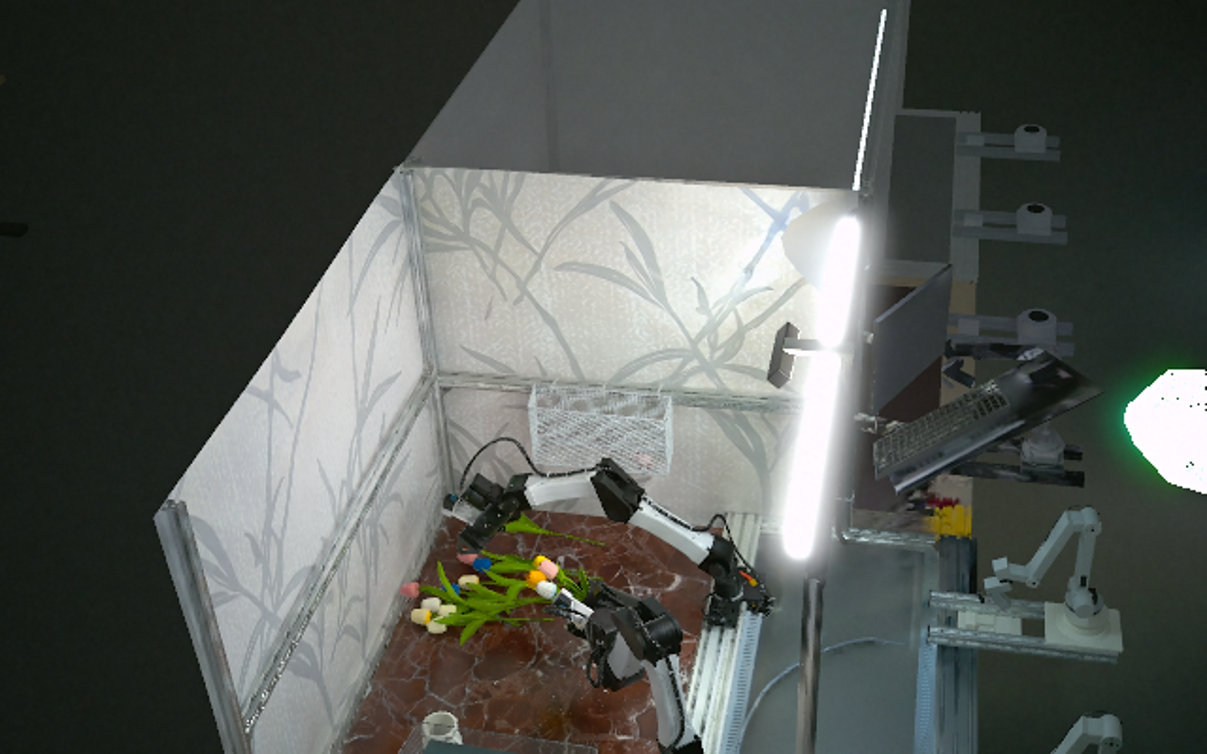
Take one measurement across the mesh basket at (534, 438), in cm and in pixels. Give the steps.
Real size ≈ 36.1 cm
Edge pixels: (530, 426), (673, 431)
Size in pixels = √((673 − 530)² + (431 − 426)²) = 143 px
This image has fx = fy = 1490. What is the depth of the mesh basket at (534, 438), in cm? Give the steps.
Depth = focal length × real size ÷ size in pixels = 1490 × 36.1 ÷ 143 = 376.1 cm
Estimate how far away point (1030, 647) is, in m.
3.292
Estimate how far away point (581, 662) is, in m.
3.351
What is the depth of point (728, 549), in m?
3.420
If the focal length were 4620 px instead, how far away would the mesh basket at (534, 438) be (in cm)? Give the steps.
Depth = focal length × real size ÷ size in pixels = 4620 × 36.1 ÷ 143 = 1166.3 cm
